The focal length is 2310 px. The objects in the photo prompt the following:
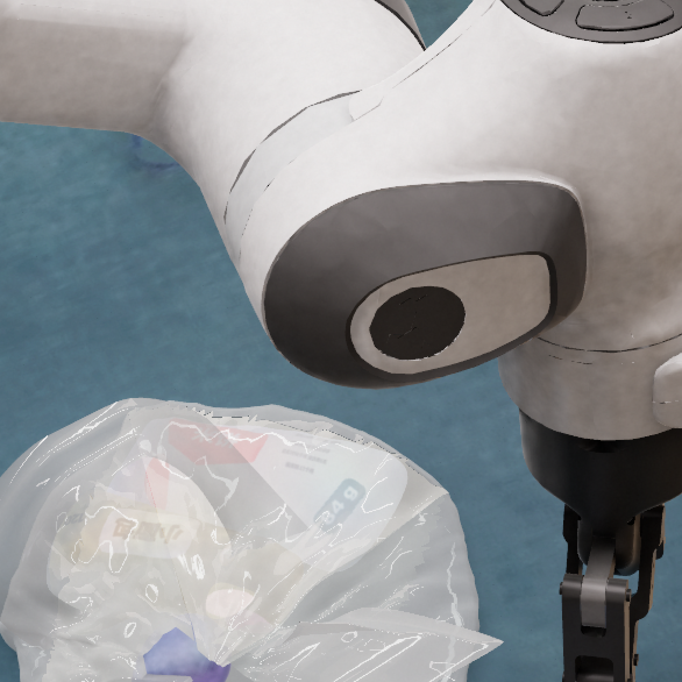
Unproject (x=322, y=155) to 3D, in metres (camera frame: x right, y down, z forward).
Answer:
(-0.006, -0.061, 0.767)

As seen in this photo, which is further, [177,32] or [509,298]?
[177,32]

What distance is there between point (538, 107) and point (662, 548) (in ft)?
1.058

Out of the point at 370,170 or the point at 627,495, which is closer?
the point at 370,170

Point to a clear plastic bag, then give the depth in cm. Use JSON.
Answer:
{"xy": [311, 653], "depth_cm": 117.4}

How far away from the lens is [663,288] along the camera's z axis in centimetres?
81.2

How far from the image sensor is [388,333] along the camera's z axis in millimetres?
769

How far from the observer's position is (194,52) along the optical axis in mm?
830

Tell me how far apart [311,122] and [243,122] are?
3.2 centimetres

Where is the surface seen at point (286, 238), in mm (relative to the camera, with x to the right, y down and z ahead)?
(-18, -34, 760)

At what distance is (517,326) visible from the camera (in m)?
0.782

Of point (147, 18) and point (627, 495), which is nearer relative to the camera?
point (147, 18)

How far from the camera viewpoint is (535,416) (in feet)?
2.833

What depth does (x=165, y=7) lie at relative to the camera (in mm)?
820

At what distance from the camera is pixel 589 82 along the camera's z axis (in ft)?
2.453

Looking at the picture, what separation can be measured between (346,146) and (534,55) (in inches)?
2.69

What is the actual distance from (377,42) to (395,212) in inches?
3.52

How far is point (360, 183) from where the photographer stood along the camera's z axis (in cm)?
75.5
